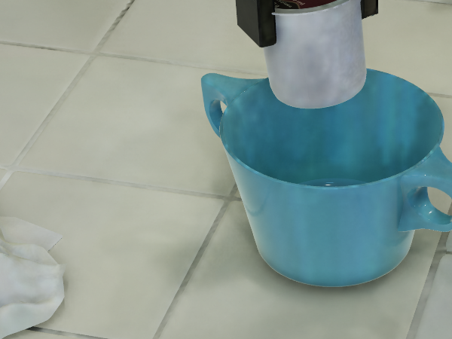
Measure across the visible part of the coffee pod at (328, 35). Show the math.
True size ≈ 3.7 cm
Edges: (276, 37), (363, 35)
Size in the image = sqrt((363 - 276)^2 + (37 - 35)^2) = 87 px
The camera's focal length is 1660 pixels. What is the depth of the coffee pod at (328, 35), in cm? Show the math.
Depth = focal length * true size / size in the image = 1660 * 3.7 / 87 = 70.6 cm
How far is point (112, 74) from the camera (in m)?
0.879
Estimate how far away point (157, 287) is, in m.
0.735
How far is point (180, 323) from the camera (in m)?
0.715
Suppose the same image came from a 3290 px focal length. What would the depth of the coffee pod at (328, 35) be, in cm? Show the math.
Depth = focal length * true size / size in the image = 3290 * 3.7 / 87 = 139.9 cm
